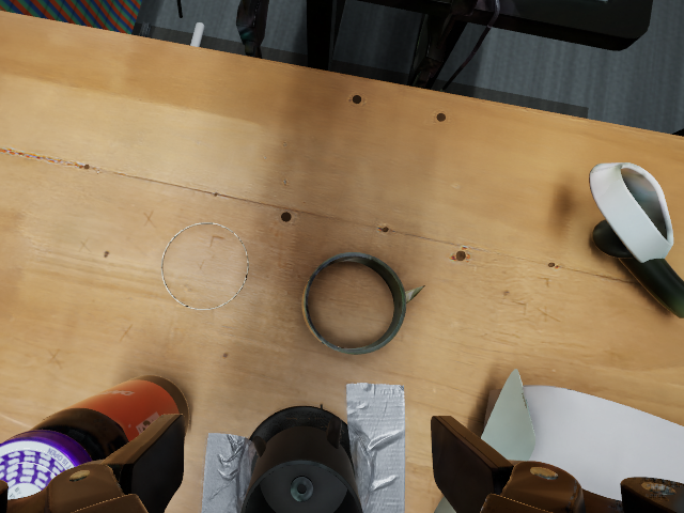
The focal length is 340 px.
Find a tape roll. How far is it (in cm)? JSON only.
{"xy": [391, 281], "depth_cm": 28.6}
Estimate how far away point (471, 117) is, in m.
0.32
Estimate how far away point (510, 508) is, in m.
0.05
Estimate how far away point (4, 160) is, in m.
0.33
